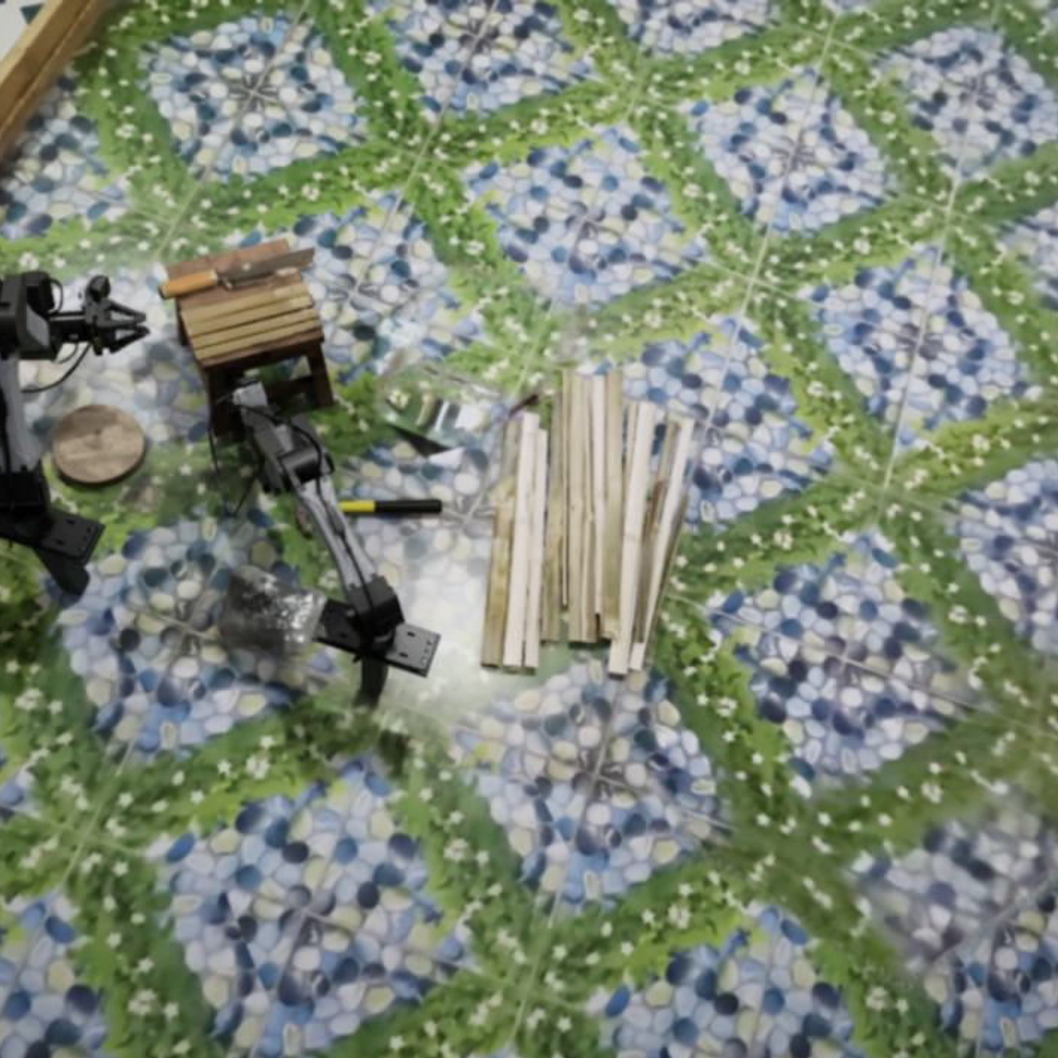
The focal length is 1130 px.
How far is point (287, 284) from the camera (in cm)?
224.4
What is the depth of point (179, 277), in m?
2.214
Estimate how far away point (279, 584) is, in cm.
228.8
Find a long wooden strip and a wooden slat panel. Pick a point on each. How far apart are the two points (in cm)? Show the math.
Long wooden strip: pixel (523, 508), depth ≈ 240.7 cm
Wooden slat panel: pixel (216, 313), depth ≈ 218.5 cm
Gap across the image ≈ 69.6 cm
Depth gap = 240.7 − 218.5 = 22.2 cm
Distance = √(gap across the image² + depth gap²) = √(69.6² + 22.2²) = 73.1 cm
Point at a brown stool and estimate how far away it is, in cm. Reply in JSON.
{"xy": [308, 341], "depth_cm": 221.2}
